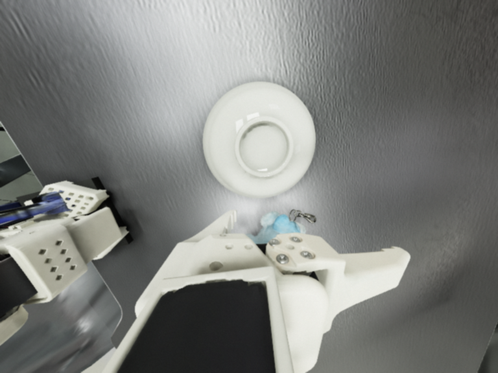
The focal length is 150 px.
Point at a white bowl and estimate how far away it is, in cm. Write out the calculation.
Position in the image: (266, 160)
Edges: (259, 81), (259, 197)
Size in pixels = 197 - 81 = 116 px
Physical size ~ 11.7 cm
Distance = focal length * physical size / size in pixels = 150 * 11.7 / 116 = 15.1 cm
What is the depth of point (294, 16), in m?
0.15
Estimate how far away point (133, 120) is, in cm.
17.7
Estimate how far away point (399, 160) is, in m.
0.20
